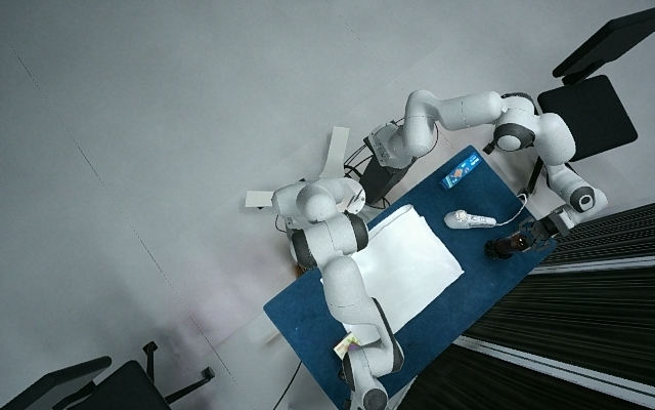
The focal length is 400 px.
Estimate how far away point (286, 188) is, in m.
1.36
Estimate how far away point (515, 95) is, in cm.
131.5
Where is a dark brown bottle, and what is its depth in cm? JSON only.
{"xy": [514, 243], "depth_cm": 153.7}
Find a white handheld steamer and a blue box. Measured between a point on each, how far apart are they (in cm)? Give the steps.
White handheld steamer: pixel (489, 221), depth ≈ 169.8 cm
Blue box: pixel (452, 177), depth ≈ 178.0 cm
Difference in the image plane ≈ 23.2 cm
Depth difference = 178.0 − 169.8 = 8.2 cm
Distance = √(difference in the image plane² + depth difference²) = √(23.2² + 8.2²) = 24.6 cm
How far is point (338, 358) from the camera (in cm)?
161.7
